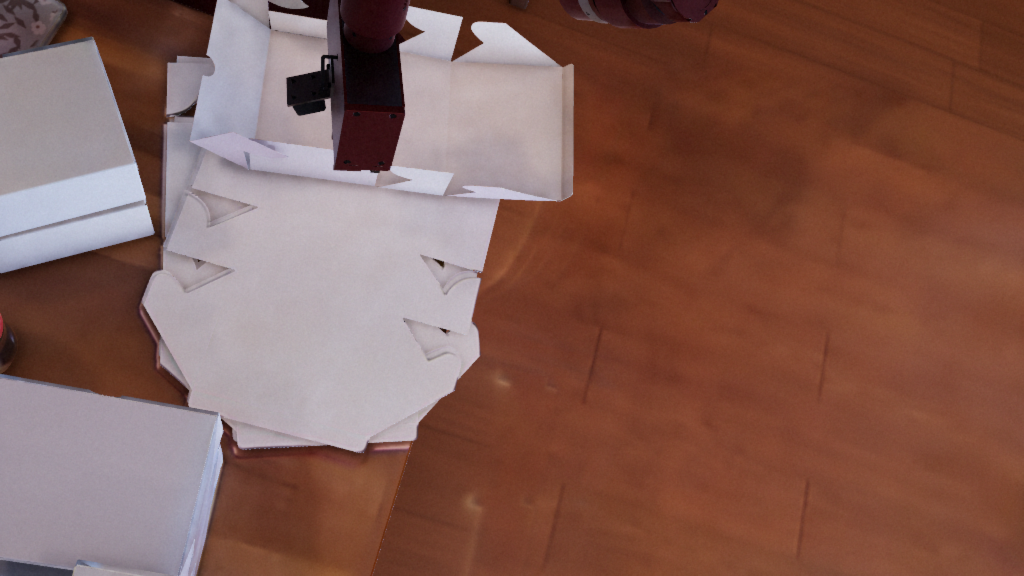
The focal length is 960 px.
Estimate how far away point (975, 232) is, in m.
2.08
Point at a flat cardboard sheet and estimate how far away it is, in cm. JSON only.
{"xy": [352, 275], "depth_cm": 90.5}
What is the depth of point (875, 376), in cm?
189.2
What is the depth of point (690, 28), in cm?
208.7
